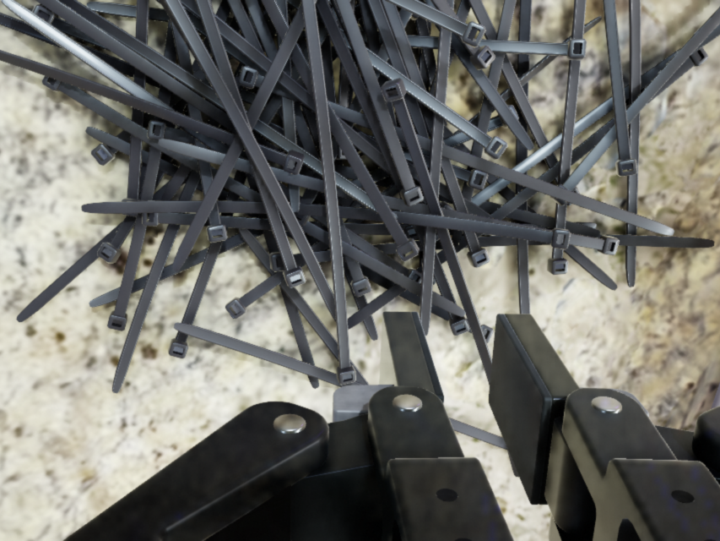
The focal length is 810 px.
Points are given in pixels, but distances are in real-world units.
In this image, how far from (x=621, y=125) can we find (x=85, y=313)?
233 mm

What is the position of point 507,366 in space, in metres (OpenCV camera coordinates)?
(0.029, 0.019, 0.159)

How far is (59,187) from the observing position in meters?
0.321

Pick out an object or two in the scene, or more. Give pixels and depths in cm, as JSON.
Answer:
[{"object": "zip tie", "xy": [345, 376], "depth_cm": 33.9}, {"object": "black zip ties", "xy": [409, 110], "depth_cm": 31.1}]

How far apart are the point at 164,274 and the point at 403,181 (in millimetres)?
106

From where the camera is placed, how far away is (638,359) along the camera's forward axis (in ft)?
1.206

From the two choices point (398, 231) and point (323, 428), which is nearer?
point (323, 428)

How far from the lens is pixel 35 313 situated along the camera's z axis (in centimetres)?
33.0

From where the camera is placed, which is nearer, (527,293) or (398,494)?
(398,494)

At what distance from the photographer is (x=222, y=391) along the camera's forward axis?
1.147ft

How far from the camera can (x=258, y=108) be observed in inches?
11.52

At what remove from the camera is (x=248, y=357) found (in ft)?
1.139

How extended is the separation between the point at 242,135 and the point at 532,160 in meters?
0.121

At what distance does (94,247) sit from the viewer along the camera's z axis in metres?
0.327

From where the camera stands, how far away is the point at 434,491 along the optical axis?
0.097 meters

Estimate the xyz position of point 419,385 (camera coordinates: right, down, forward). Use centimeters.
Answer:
(1.0, 1.9, 13.6)

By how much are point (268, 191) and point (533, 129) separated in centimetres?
11.3

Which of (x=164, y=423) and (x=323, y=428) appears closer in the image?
(x=323, y=428)
